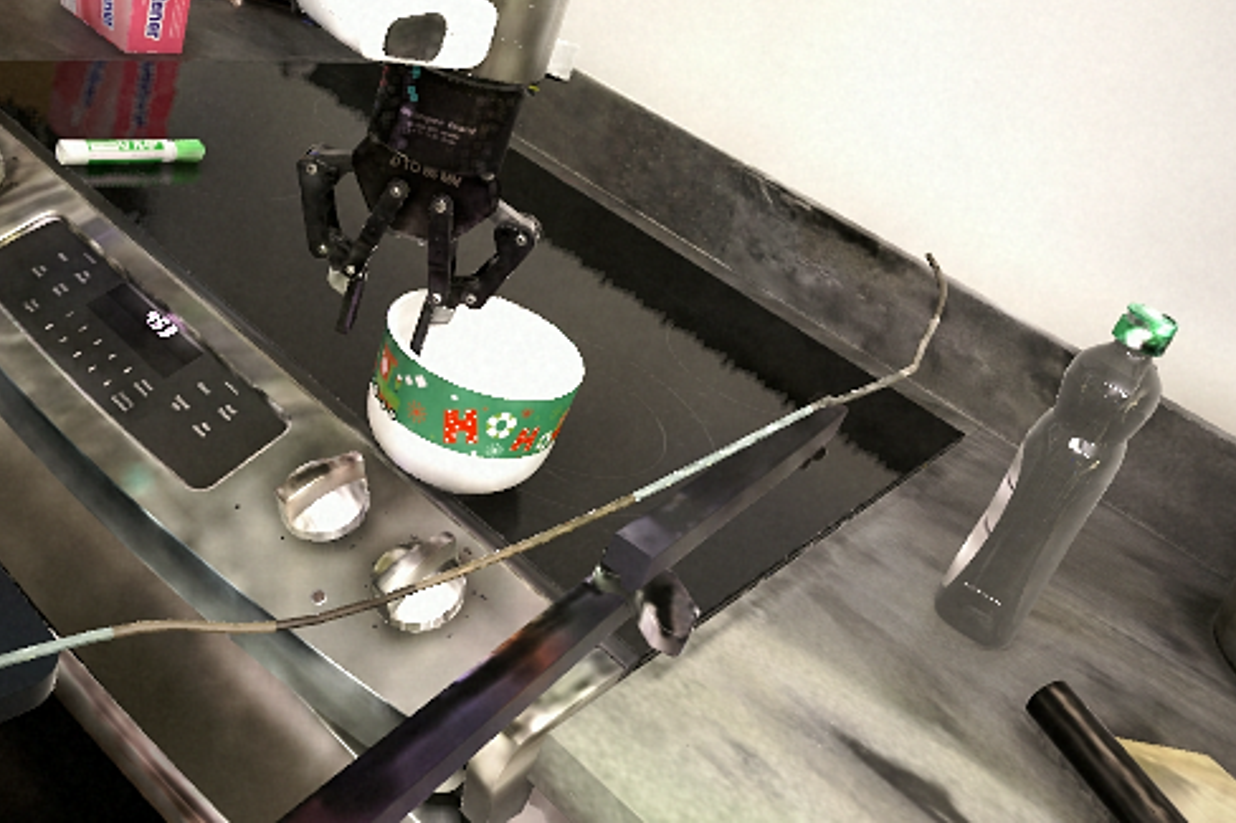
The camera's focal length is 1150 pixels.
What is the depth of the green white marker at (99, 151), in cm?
88.4
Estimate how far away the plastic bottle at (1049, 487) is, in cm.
72.7
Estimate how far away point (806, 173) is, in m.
1.137
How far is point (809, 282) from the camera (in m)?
1.131
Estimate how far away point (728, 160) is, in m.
1.160
